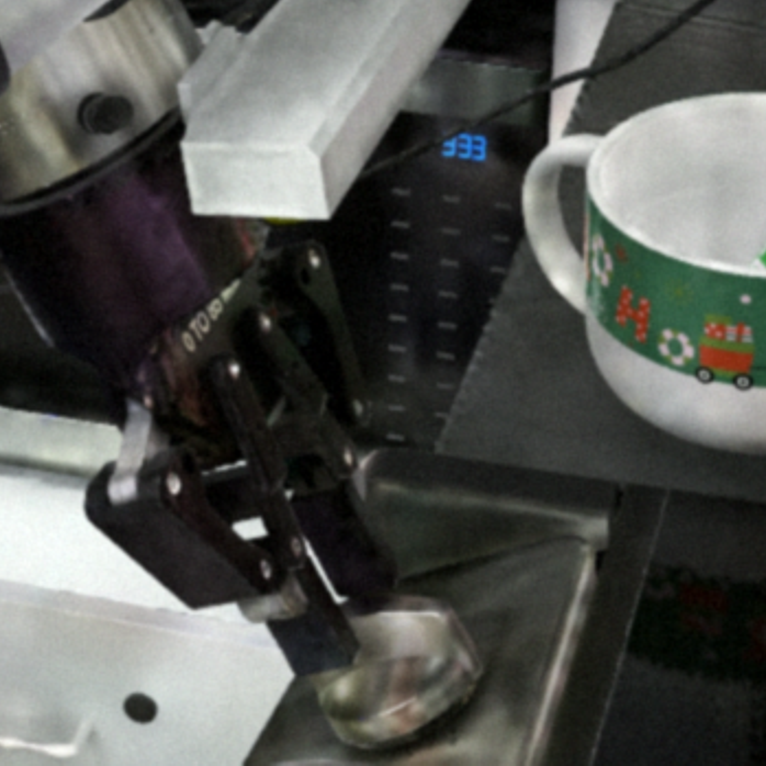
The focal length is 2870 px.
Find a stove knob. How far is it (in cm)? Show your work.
Position in the image: (374, 703)
Edges: (358, 599), (422, 726)
Apparent span = √((422 - 358)² + (726 - 599)²) = 142 px
Real span ≈ 4.4 cm
Distance from the camera = focal length × real span / apparent span = 2870 × 4.4 / 142 = 88.9 cm
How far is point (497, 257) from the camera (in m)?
1.624
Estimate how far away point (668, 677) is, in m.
0.874
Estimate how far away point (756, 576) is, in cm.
91.4
